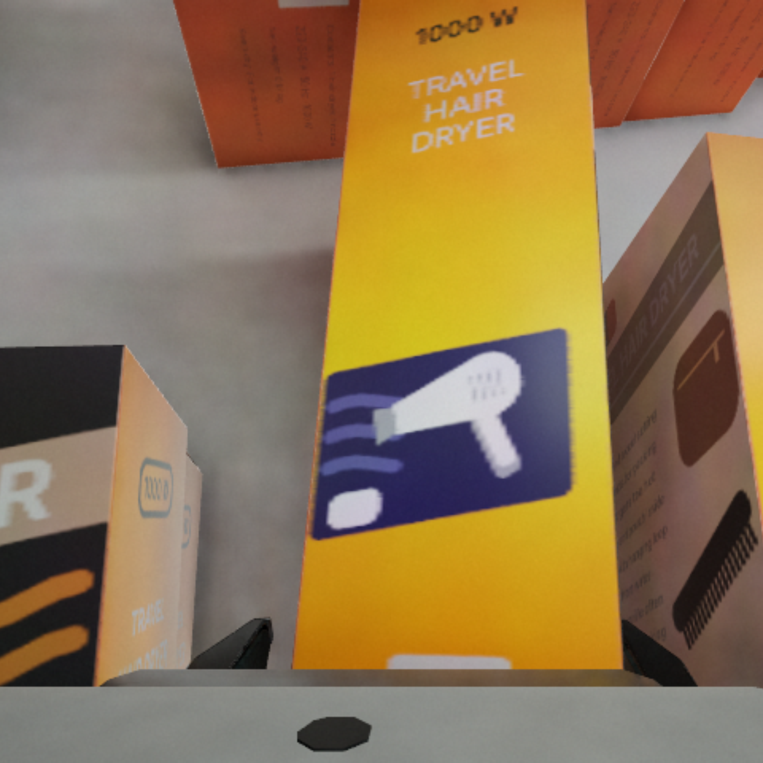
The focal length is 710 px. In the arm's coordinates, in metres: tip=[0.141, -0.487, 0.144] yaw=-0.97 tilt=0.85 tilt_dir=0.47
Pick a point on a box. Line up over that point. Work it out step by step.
Box: pixel (716, 75)
Spot straight below the gripper: (409, 636)
Gap right in the picture ≈ 0.122 m
Gap up in the picture ≈ 0.221 m
Picture right, in the arm's axes = (cos(yaw), sin(yaw)) = (cos(-0.97), sin(-0.97)) = (0.565, -0.825)
Picture up, in the arm's axes = (-sin(yaw), cos(yaw)) = (0.825, 0.565)
Move = gap right * picture right + gap up * picture up = 0.122 * (0.565, -0.825) + 0.221 * (0.825, 0.565) = (0.251, 0.024) m
Goal = tip + move = (0.141, -0.487) + (0.251, 0.024) = (0.392, -0.463) m
Distance to move = sqrt(0.251^2 + 0.024^2) = 0.252 m
Lined up before moving (within 0.02 m)? 0.252 >= 0.02, so no
